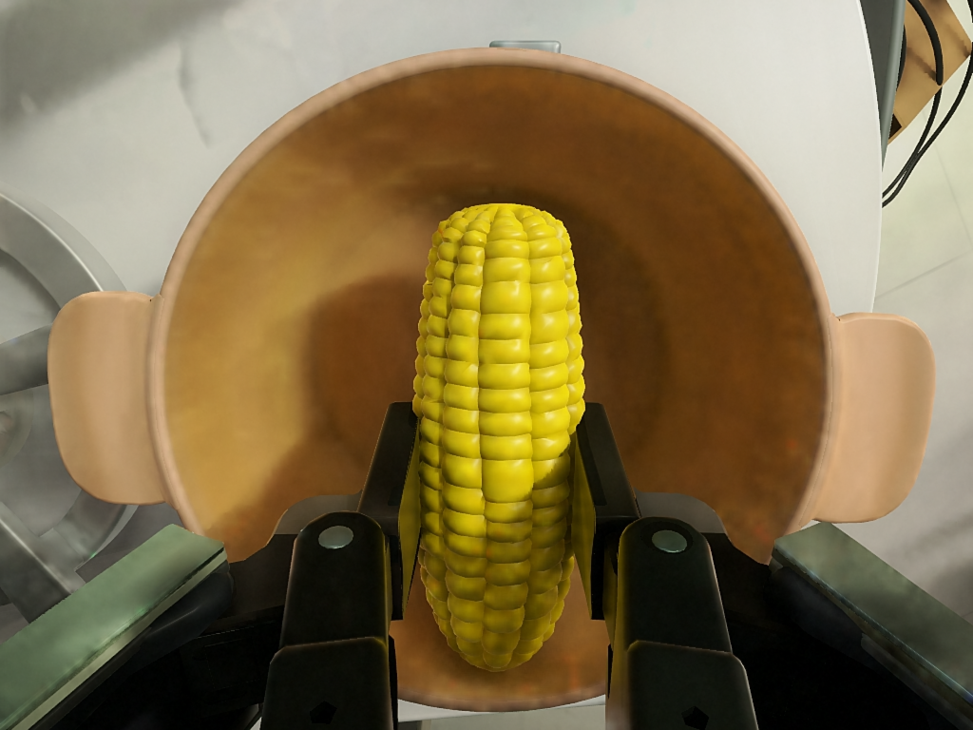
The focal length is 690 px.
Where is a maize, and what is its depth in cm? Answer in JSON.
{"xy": [519, 283], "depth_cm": 11.1}
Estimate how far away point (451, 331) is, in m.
0.11
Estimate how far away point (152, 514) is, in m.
0.21
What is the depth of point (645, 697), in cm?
6.4
